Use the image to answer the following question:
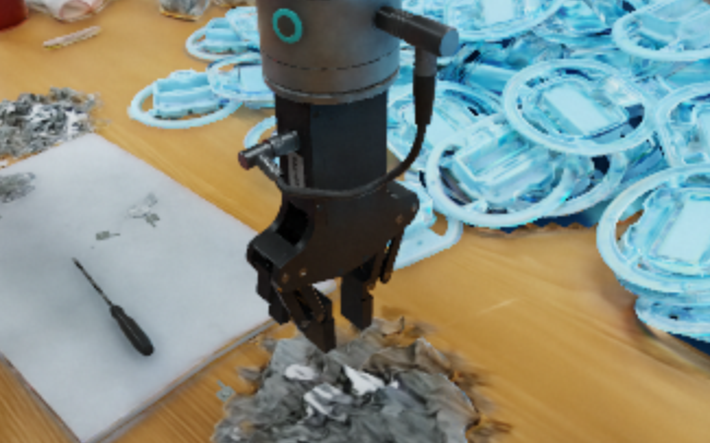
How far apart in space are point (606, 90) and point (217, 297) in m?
0.319

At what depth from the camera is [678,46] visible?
0.600 meters

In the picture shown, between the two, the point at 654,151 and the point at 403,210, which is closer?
the point at 403,210

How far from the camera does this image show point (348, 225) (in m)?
0.367

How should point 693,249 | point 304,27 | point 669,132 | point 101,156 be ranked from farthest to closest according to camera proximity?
1. point 101,156
2. point 669,132
3. point 693,249
4. point 304,27

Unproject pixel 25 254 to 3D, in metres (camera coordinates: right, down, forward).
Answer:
(-0.234, 0.023, 0.549)

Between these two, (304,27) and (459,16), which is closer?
(304,27)

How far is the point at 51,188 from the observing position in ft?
2.031

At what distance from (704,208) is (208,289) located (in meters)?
0.307

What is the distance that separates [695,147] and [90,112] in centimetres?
51.1

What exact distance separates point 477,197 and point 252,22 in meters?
0.362

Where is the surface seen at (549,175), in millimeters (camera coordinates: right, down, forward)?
(133, -31, 567)

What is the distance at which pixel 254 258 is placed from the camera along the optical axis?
1.191 feet

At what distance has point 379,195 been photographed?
372 millimetres

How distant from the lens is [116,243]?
556 millimetres

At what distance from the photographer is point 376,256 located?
0.401 meters

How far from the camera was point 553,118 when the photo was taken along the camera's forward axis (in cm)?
59.2

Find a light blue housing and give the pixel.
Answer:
(518, 160)
